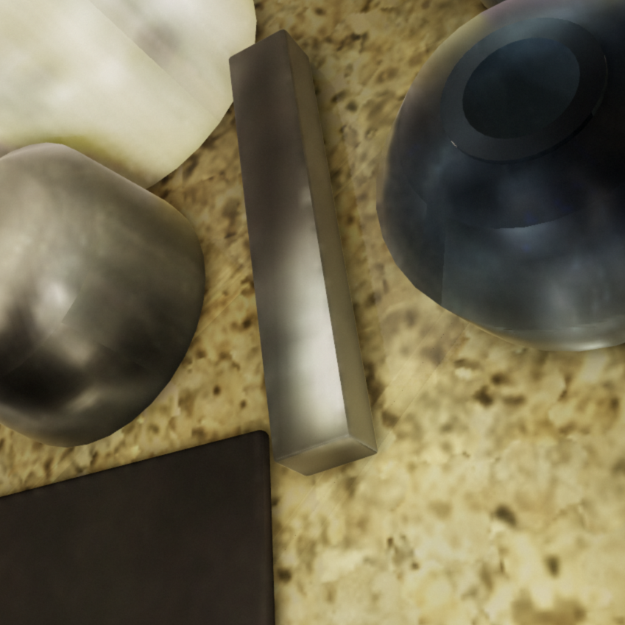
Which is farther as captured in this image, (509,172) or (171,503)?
(171,503)

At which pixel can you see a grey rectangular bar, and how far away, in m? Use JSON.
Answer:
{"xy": [338, 403], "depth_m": 0.299}

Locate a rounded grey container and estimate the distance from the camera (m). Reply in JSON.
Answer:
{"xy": [90, 335], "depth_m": 0.339}

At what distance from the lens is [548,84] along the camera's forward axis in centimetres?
29.2

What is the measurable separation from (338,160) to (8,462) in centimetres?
19.7

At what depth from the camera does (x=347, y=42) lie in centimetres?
39.7

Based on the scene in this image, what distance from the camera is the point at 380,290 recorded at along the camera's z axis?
33.7 centimetres

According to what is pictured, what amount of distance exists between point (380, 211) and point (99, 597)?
0.580ft

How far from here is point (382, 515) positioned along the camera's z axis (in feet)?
0.99

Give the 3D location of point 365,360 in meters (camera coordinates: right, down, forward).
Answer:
(0.019, 0.017, 0.329)

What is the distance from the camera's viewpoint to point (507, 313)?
0.26 metres

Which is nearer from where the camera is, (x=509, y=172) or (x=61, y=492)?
(x=509, y=172)

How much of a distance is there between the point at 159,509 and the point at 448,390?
11.9 cm

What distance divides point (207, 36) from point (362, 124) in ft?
0.28

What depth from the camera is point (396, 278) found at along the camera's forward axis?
336 millimetres

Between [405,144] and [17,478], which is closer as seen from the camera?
[405,144]

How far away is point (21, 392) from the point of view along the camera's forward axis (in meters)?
0.34

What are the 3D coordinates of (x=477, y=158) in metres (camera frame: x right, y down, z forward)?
(0.047, -0.044, 0.256)

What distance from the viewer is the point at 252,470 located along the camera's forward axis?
326mm
